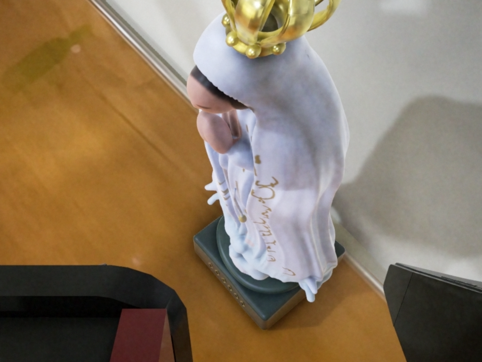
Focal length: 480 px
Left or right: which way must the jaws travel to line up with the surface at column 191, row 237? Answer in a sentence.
Relative to the gripper, the surface at column 191, row 237 is on the left.
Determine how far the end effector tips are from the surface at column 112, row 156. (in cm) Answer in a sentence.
The distance separating the surface at column 112, row 156 from the fingertips is 29cm.
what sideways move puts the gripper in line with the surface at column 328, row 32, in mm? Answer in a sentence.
With respect to the gripper tips, the lateral displacement of the surface at column 328, row 32 is 38mm right.
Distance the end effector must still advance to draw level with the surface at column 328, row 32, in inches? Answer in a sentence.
Ignoring sideways offset, the surface at column 328, row 32 is ahead of the fingertips along the tool axis by 4in.
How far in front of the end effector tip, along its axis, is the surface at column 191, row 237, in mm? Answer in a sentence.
Ignoring sideways offset, the surface at column 191, row 237 is ahead of the fingertips along the tool axis by 168mm.
